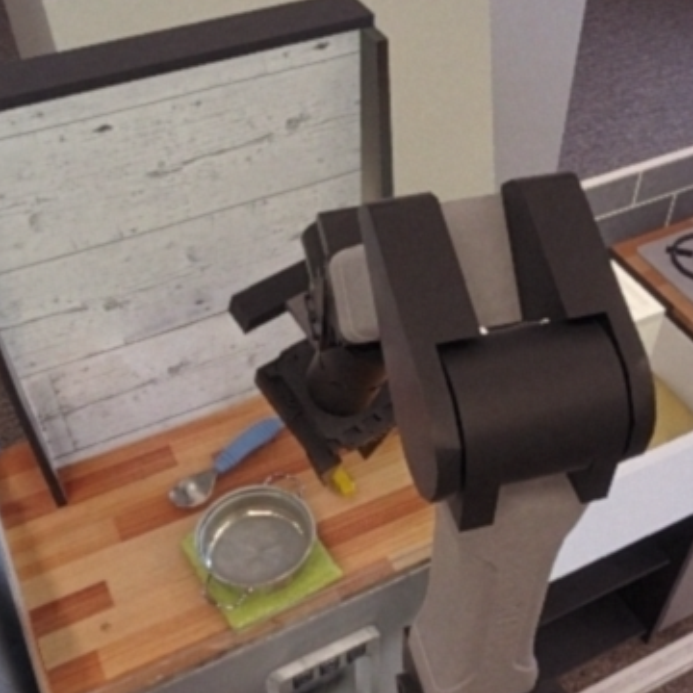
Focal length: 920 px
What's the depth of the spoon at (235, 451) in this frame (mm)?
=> 849mm
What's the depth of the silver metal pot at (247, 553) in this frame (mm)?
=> 775mm
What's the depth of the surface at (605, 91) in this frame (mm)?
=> 2391mm
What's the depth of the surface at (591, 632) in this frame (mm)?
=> 1257mm
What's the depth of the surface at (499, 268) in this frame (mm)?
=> 403mm
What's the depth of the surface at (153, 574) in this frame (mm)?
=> 775mm
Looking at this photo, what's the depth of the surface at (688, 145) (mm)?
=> 2205mm
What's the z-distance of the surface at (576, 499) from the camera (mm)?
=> 380mm
